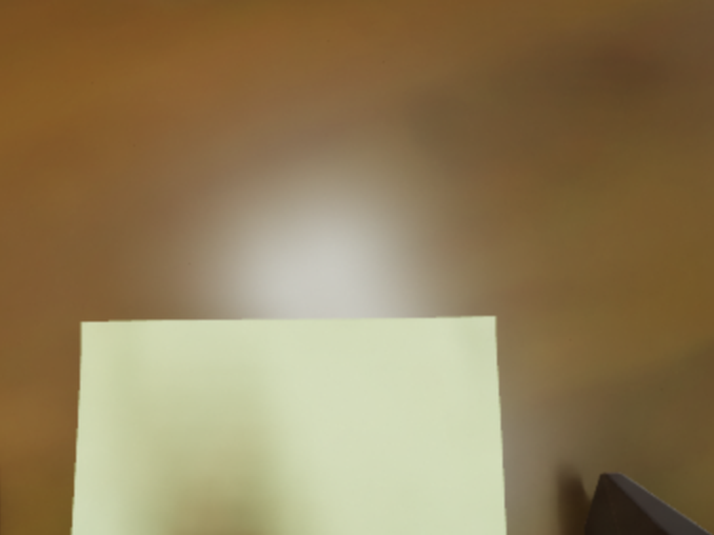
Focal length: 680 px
[request] Tell me the distance between the yellow-green sticky note at column 330, row 503 and point column 86, row 419. I need it in mm.
[reply] About 46 mm.
[request] How much farther away does point column 242, row 351 sit than point column 654, row 520 in mm?
[reply] 32 mm, approximately.
[request] Looking at this photo, what's the depth of point column 362, row 381 in mm?
[reply] It's about 122 mm away.
